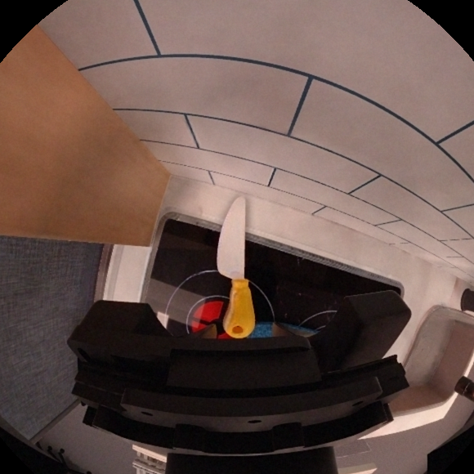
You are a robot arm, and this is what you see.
Can you confirm the jaws are lined up with the surface at (299, 275) to within 0.04 m? True or false?
Answer:
false
Can you confirm the jaws are lined up with the surface at (223, 299) to within 0.031 m? True or false?
Answer:
true
How big a vertical shift, in the gripper's own frame, aims the gripper at the surface at (301, 167) in m?
Answer:
up by 0.117 m
How distant is the knife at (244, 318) from the gripper fingertips in m?
Answer:
about 0.013 m
In this picture, the surface at (301, 167) is left of the gripper or right?
Answer:
right
